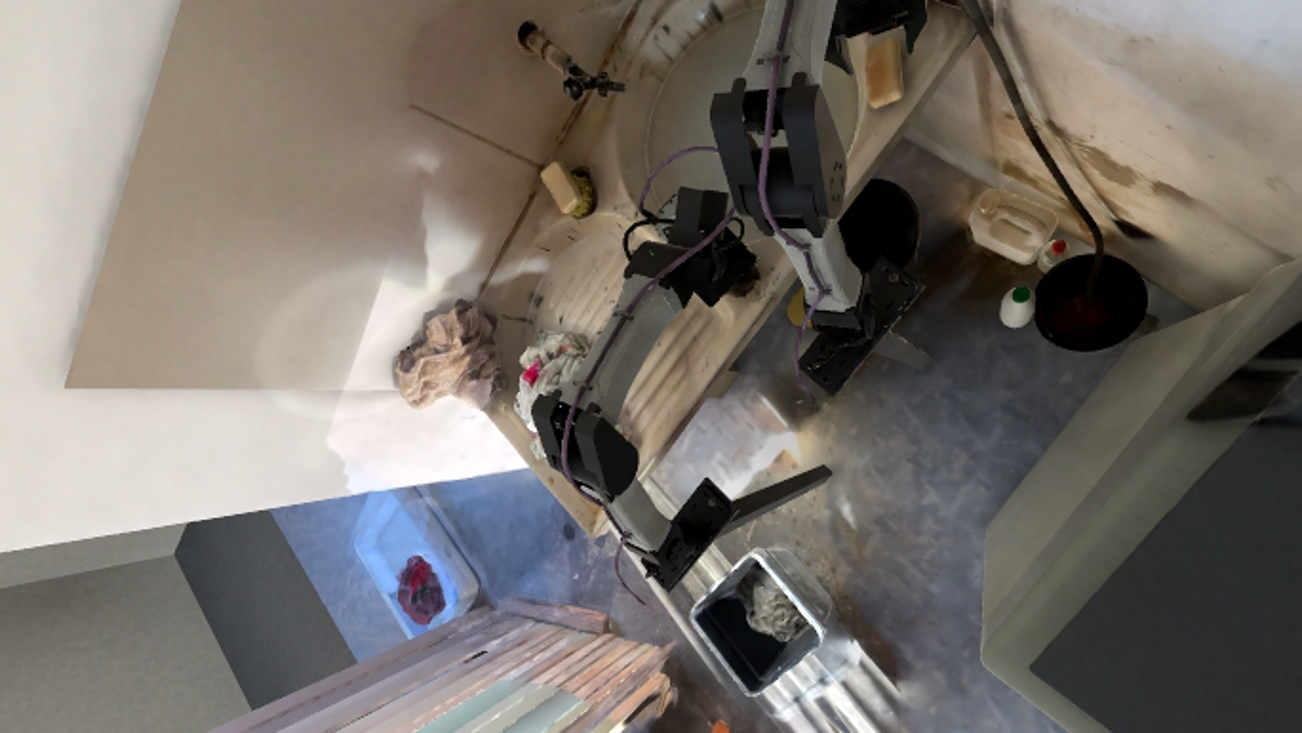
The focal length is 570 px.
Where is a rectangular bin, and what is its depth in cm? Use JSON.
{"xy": [743, 657], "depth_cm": 171.8}
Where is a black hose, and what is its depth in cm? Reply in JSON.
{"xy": [985, 37], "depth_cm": 78.8}
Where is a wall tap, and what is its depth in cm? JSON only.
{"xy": [552, 54], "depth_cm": 88.0}
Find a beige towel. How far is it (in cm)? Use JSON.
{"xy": [425, 368], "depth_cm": 113.2}
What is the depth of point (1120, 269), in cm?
129.5
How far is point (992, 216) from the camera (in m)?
1.336
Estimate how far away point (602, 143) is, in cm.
108.1
